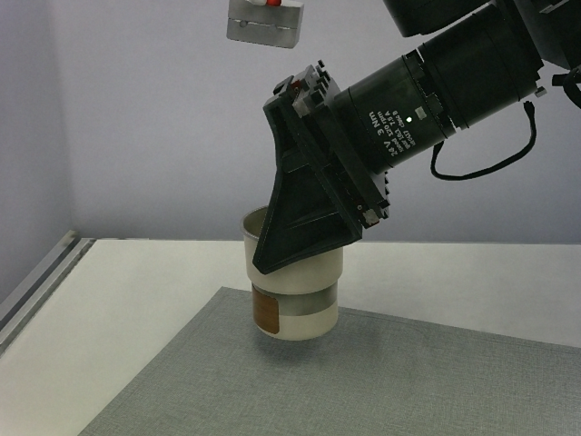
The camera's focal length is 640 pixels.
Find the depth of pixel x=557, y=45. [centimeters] Roughly 34.0 cm
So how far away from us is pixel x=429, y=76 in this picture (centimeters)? Roughly 37.2 cm
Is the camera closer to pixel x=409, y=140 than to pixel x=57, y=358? Yes
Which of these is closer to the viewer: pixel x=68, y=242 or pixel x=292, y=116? Pixel x=292, y=116
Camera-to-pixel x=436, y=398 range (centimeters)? Roughly 45.9 cm
